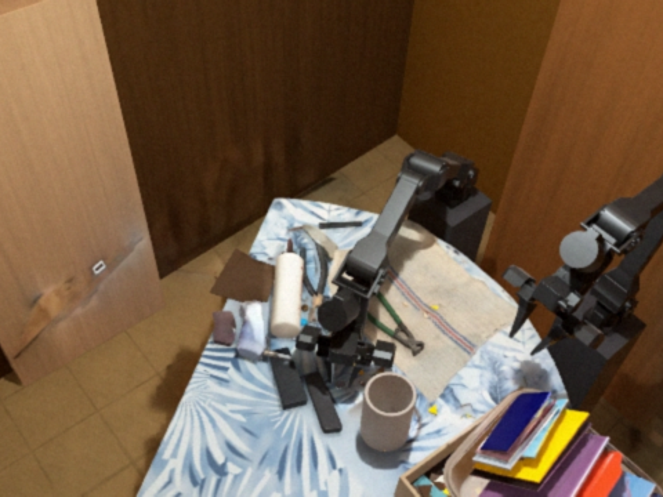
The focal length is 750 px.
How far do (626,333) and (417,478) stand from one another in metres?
0.588

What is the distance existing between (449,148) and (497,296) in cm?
133.4

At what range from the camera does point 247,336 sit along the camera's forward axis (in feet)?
4.911

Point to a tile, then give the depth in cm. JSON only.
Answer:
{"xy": [475, 459], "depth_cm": 126.2}

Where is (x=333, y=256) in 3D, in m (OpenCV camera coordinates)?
(0.005, 0.017, 1.647)

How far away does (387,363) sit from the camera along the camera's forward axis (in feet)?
4.576

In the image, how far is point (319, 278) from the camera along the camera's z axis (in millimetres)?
1630

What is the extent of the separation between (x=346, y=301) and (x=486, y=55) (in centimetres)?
145.1

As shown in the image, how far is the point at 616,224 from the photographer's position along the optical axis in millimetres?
1165

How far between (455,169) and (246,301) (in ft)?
1.728

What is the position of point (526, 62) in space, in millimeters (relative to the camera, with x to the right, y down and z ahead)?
(616, -586, 2344)

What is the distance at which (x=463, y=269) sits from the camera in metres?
1.666

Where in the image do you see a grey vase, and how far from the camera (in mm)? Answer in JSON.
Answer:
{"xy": [387, 391], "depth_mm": 1373}

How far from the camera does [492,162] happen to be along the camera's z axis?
106.43 inches

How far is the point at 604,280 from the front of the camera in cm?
147.3

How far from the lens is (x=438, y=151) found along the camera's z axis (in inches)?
115.31

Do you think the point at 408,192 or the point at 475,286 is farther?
the point at 475,286

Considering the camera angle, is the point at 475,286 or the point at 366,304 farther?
the point at 475,286

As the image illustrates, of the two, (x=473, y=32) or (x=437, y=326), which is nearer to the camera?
(x=437, y=326)
